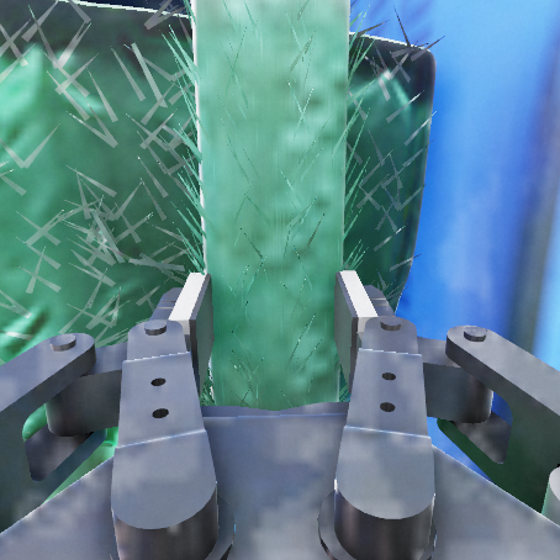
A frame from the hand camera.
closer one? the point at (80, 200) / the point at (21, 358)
The point at (21, 358).

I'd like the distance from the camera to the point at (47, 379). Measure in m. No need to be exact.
Roughly 0.10 m.

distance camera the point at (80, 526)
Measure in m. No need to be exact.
Roughly 0.07 m.

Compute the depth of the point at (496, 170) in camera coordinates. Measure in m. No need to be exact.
Roughly 0.16 m.

